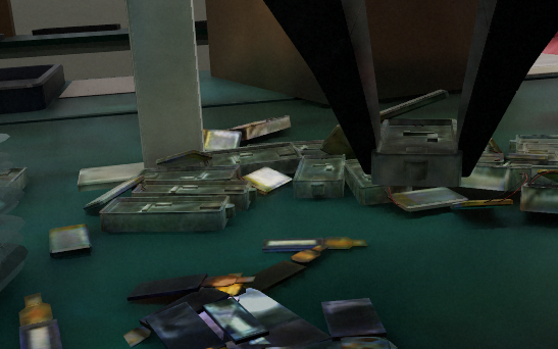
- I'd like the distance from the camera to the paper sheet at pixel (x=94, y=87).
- 88.7cm
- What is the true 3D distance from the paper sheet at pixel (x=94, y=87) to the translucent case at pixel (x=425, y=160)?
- 77.4cm
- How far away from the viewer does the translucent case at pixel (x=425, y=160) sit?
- 18.3cm
